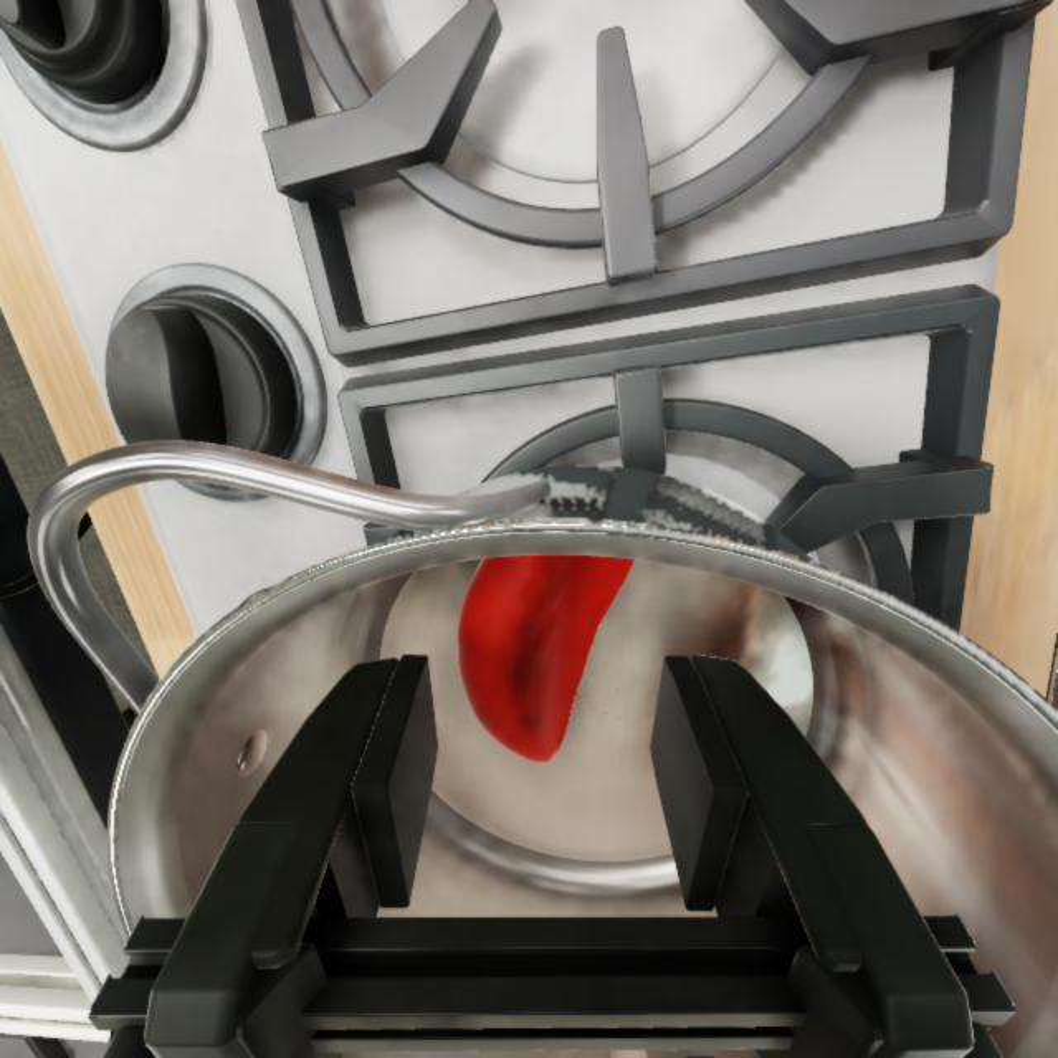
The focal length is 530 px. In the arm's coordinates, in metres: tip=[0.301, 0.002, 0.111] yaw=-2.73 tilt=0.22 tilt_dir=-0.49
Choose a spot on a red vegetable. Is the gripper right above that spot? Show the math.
Red vegetable: at (519, 600)
Going straight down, the gripper lands at: (552, 675)
Error right in the picture ≈ -0.005 m
Error up in the picture ≈ 0.021 m
Picture right, in the arm's axes = (cos(yaw), sin(yaw)) = (cos(-2.73), sin(-2.73)) = (-0.916, -0.400)
Picture up, in the arm's axes = (-sin(yaw), cos(yaw)) = (0.400, -0.916)
Move = error right × picture right + error up × picture up = -0.005 × (-0.916, -0.400) + 0.021 × (0.400, -0.916) = (0.013, -0.017) m
Goal = tip + move = (0.301, 0.002) + (0.013, -0.017) = (0.314, -0.015) m
Distance to move = √(0.013² + (-0.017)²) = 0.021 m
Lined up (within 0.02 m)? 0.021 ≥ 0.02, so no
